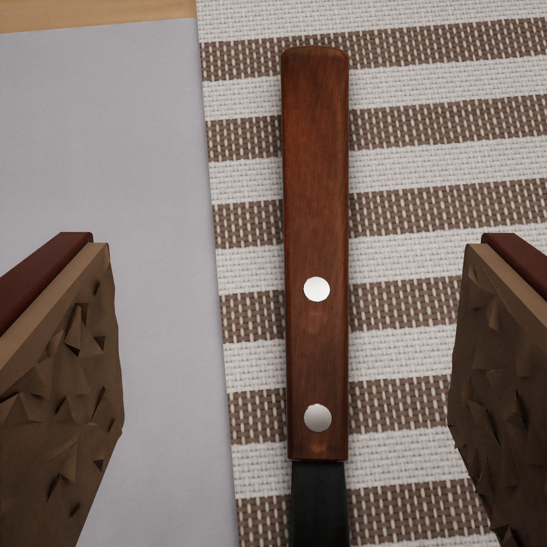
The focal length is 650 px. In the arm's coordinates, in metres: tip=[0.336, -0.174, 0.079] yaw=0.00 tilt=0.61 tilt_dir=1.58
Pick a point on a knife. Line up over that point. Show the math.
Knife: at (317, 347)
Going straight down, the gripper lands at: (281, 391)
Offset right in the image ≈ 0.008 m
Offset up in the image ≈ 0.008 m
Image right, in the arm's axes = (cos(yaw), sin(yaw)) = (cos(0.00), sin(0.00)) = (1.000, 0.000)
Image up, in the arm's axes = (-sin(yaw), cos(yaw)) = (0.000, 1.000)
Move = offset right × image right + offset up × image up = 0.008 × (1.000, 0.000) + 0.008 × (0.000, 1.000) = (0.008, 0.008) m
Goal = tip + move = (0.336, -0.174) + (0.008, 0.008) = (0.344, -0.166) m
Length of the move = √(0.008² + 0.008²) = 0.011 m
Lined up already (within 0.02 m)? 0.011 < 0.02, so yes
